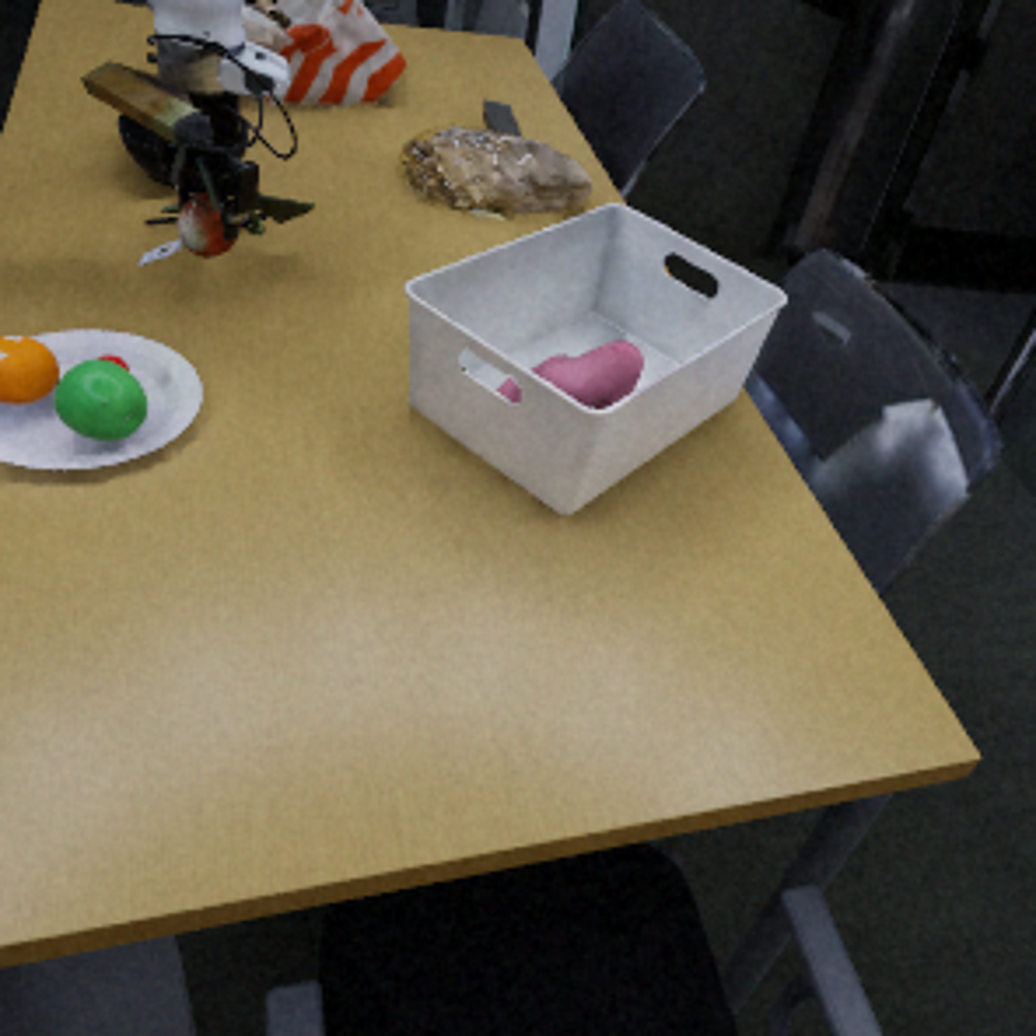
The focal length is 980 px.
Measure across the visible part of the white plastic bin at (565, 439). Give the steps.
True span ≈ 31.9 cm
Edge pixels: (469, 255), (697, 423)
Apparent span = √((697 - 469)² + (423 - 255)²) = 283 px
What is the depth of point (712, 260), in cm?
119.4
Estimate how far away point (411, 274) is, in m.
1.325
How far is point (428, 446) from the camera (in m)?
1.071
